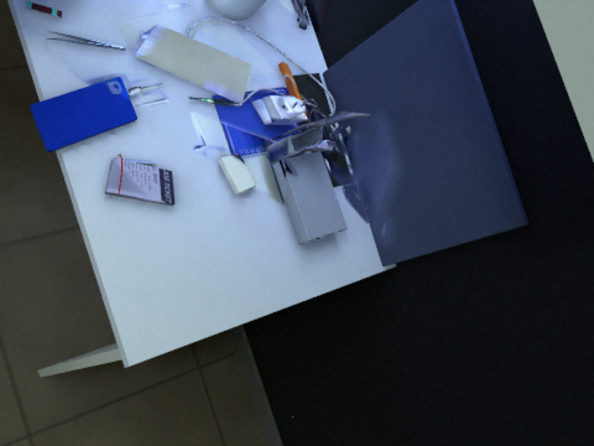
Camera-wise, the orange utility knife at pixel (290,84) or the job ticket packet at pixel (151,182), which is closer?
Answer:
the job ticket packet
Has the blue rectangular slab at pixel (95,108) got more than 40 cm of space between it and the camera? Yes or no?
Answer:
yes
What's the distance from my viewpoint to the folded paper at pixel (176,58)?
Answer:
about 105.6 cm
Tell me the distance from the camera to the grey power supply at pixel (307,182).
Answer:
about 112.0 cm
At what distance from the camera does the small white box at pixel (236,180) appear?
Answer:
about 107.3 cm
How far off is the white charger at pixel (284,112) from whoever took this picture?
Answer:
about 111.3 cm
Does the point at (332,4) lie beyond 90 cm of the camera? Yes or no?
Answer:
yes
